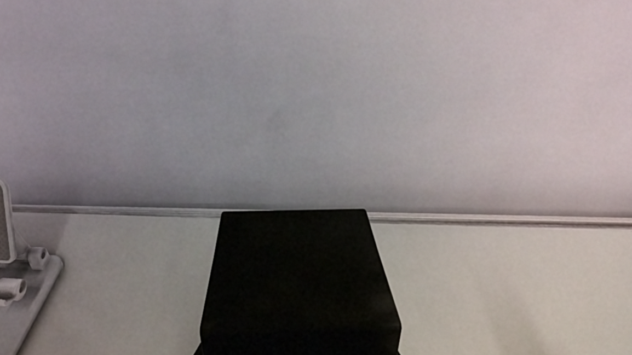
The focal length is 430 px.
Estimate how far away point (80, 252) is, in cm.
39.7
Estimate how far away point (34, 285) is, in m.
0.359
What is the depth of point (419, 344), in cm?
34.0
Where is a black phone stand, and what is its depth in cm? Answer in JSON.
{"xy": [293, 322], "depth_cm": 5.3}
